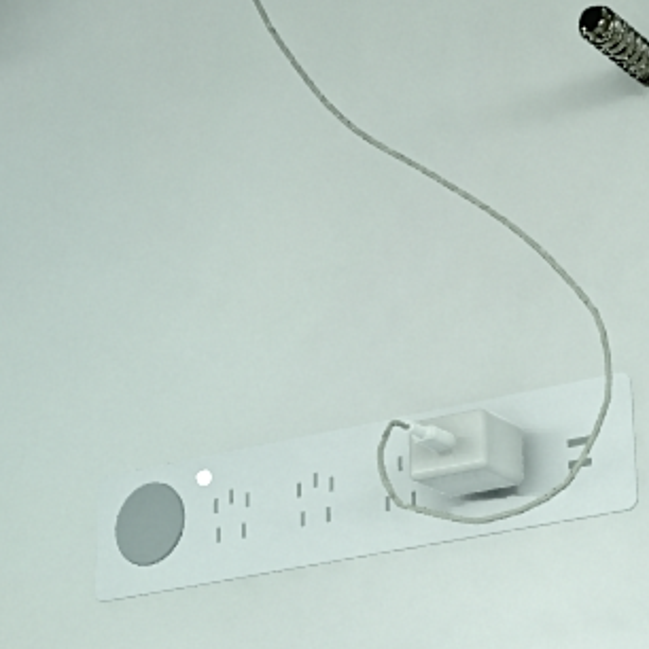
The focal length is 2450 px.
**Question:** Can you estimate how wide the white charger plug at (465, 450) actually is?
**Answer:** 46 millimetres.

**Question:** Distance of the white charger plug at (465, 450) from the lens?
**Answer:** 969 millimetres.

